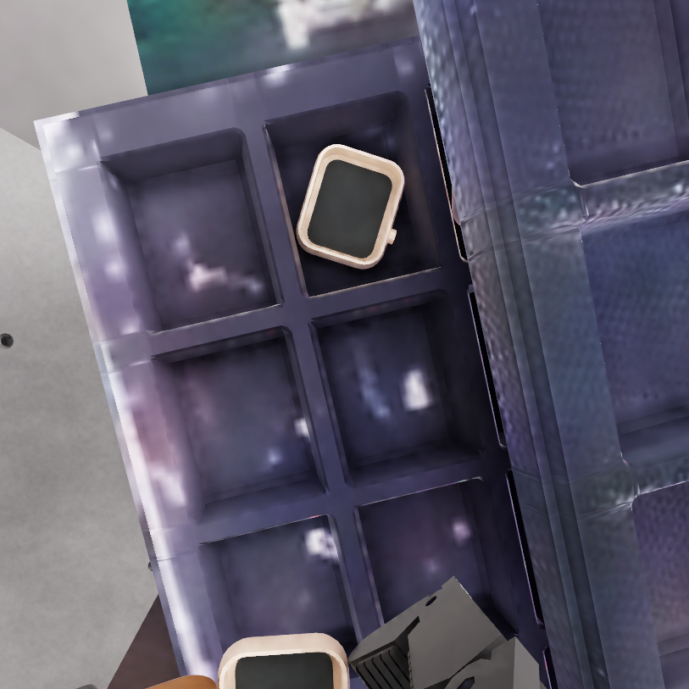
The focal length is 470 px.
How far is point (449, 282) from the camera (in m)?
0.18
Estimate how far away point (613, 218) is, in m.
0.13
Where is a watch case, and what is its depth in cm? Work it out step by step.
Position in the image: (353, 226)
Opposite edges: (336, 261), (368, 153)
Apparent span = √((368 − 336)² + (261 − 153)²) = 113 px
True span ≈ 4.5 cm
Distance = focal length × true span ÷ apparent span = 470 × 4.5 ÷ 113 = 18.7 cm
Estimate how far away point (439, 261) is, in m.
0.18
